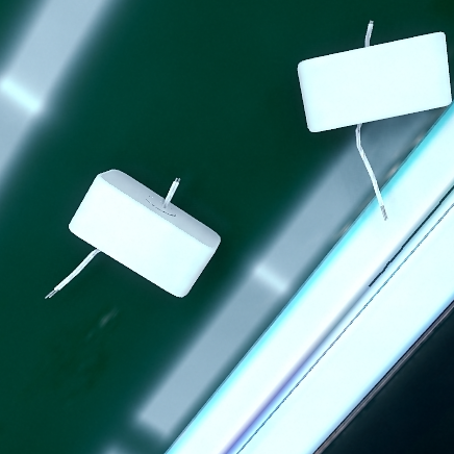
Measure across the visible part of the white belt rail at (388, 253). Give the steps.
True size ≈ 4.3 cm
Endpoints: (353, 221), (446, 307)
Apparent size = √((446 - 353)² + (307 - 221)²) = 127 px
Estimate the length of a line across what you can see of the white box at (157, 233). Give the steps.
True size ≈ 4.0 cm
Endpoints: (76, 234), (216, 233)
Apparent size = √((216 - 76)² + (234 - 233)²) = 140 px
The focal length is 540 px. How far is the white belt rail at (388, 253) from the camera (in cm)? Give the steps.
Depth = focal length · true size / apparent size = 540 · 4.3 / 127 = 18.3 cm
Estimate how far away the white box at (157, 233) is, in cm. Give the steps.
Depth = focal length · true size / apparent size = 540 · 4.0 / 140 = 15.4 cm
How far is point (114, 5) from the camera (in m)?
0.15
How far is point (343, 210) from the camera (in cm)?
17.0
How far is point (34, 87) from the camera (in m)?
0.16
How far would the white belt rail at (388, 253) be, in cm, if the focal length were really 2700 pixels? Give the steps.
Depth = focal length · true size / apparent size = 2700 · 4.3 / 127 = 91.4 cm
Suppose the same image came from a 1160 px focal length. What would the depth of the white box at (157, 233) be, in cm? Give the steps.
Depth = focal length · true size / apparent size = 1160 · 4.0 / 140 = 33.1 cm
